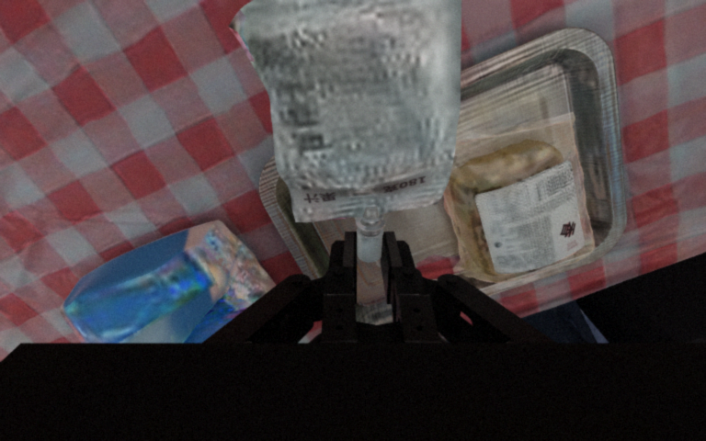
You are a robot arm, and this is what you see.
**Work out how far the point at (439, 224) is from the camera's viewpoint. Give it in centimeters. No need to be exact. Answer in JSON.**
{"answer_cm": 31}

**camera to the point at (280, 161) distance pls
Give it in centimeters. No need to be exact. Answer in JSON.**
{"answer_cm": 17}

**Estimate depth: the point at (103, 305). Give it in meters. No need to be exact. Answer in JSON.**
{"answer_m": 0.27}

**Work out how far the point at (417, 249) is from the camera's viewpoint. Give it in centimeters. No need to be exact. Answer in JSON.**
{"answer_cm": 32}

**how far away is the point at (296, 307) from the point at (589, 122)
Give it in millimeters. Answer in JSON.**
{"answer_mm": 243}

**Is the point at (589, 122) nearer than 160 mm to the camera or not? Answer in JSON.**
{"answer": false}

